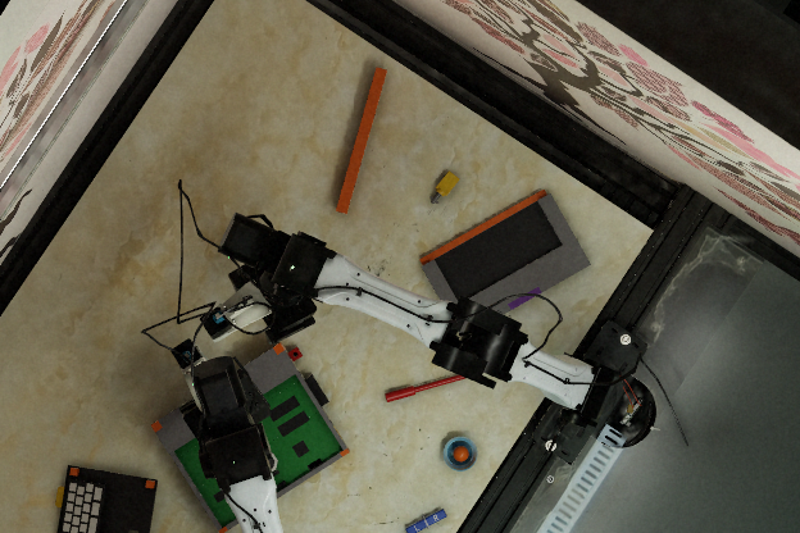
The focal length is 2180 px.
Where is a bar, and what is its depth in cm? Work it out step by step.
Location: (355, 154)
Edges: (341, 212), (382, 68)
Size in pixels = √((382 − 341)² + (212 − 68)²) = 150 px
Real size ≈ 21.1 cm
Depth = focal length × real size / size in pixels = 2180 × 21.1 / 150 = 306.7 cm
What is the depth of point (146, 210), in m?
3.06
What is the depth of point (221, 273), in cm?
306.4
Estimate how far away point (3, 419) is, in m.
3.04
